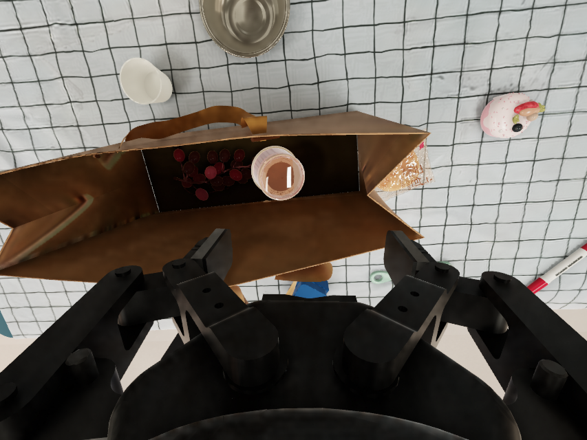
### What's the depth of the surface at (x=235, y=3) in this frame?
41.2cm.

### Which one is closer up, the surface at (x=153, y=155) or the pink cake toy @ (x=513, y=115)?
The pink cake toy @ (x=513, y=115).

### Looking at this photo, what's the depth of the dark red grapes @ (x=191, y=172)?
46.5cm.

